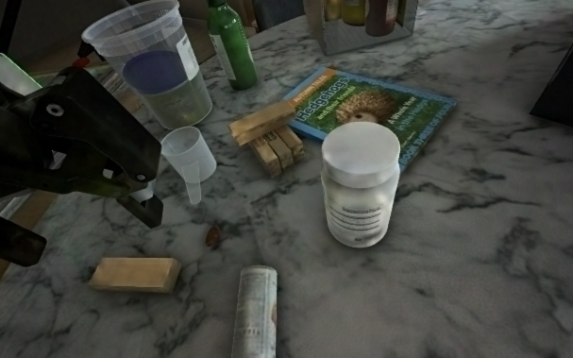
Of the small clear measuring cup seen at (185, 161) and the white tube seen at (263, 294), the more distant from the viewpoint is the small clear measuring cup.
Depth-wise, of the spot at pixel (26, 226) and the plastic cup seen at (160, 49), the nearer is the plastic cup seen at (160, 49).
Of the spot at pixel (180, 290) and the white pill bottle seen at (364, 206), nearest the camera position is the white pill bottle seen at (364, 206).
